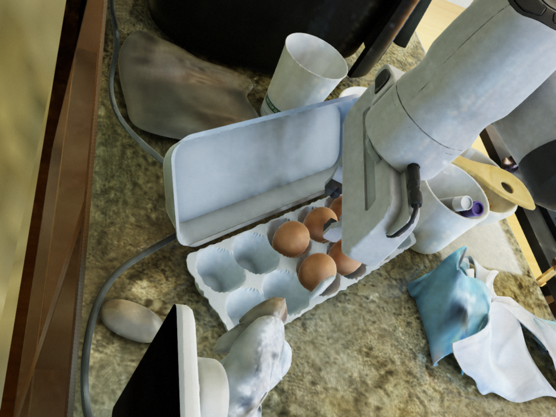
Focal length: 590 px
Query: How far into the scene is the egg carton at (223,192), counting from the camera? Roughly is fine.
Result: About 61 cm.
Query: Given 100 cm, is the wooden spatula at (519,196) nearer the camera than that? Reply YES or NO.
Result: YES.
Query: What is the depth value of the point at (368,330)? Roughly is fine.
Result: About 63 cm.
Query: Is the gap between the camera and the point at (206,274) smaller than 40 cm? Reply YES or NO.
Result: NO.
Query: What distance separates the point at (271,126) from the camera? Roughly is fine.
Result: About 64 cm.
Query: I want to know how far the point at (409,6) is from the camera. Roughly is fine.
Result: About 80 cm.
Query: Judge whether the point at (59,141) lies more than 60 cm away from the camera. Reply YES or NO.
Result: YES.
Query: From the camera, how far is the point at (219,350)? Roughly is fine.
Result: About 49 cm.
